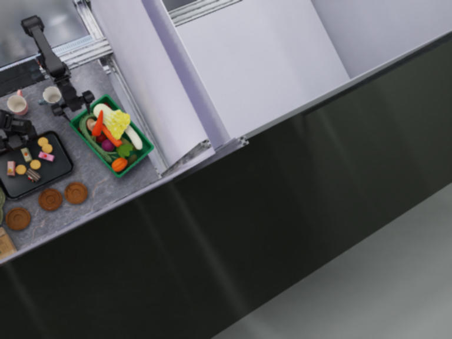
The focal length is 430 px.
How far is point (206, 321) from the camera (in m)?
2.990
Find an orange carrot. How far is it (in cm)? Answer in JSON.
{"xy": [125, 148], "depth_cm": 211.2}
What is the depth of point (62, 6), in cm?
220.9
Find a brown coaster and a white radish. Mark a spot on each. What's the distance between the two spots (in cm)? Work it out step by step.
Brown coaster: pixel (54, 196), depth ≈ 209.6 cm
White radish: pixel (137, 142), depth ≈ 214.7 cm
Gap in the image plane ≈ 48.3 cm
Depth gap = 214.7 - 209.6 = 5.1 cm
Total distance = sqrt(gap in the image plane^2 + depth gap^2) = sqrt(48.3^2 + 5.1^2) = 48.6 cm
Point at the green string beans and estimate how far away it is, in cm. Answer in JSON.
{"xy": [84, 129], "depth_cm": 212.1}
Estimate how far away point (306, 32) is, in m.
2.572
